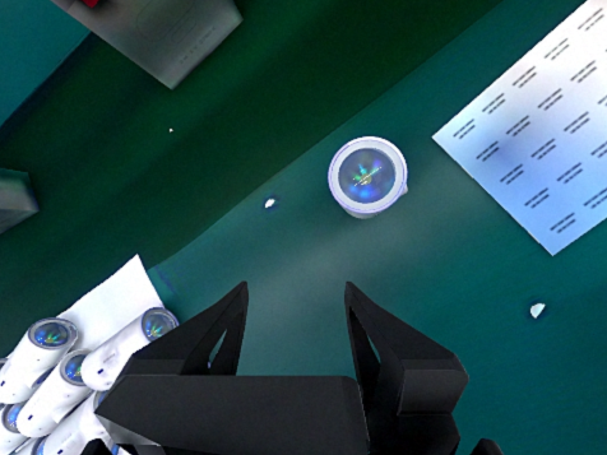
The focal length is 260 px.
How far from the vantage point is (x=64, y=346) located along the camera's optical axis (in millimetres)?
302

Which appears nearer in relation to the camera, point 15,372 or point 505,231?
point 505,231

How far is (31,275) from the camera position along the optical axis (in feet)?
1.14

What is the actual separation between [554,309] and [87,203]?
514 millimetres

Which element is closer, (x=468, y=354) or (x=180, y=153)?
(x=468, y=354)

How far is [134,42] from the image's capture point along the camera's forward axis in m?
0.24

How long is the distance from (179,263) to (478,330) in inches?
12.39

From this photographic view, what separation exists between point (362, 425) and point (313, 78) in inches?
11.35

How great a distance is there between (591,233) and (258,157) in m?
0.30

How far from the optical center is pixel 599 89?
0.710 ft

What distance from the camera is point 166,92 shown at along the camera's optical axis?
30.5cm

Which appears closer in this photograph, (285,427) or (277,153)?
(285,427)

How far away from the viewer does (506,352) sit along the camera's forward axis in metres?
0.23

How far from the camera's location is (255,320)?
0.28 m

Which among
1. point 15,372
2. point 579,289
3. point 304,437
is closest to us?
point 304,437

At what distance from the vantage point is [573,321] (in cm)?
22.1

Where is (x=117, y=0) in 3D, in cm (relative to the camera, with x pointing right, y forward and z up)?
(-14.8, 20.5, 18.0)

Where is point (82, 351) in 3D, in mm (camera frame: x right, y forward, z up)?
(-271, 307, -151)

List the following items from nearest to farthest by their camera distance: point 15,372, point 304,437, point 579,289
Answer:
point 304,437, point 579,289, point 15,372

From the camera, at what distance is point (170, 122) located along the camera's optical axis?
304mm

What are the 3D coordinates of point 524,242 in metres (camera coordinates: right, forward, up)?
(0.191, 0.228, -0.014)

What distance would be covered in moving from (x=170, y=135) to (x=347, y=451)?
338 millimetres

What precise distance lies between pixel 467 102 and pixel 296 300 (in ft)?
0.81
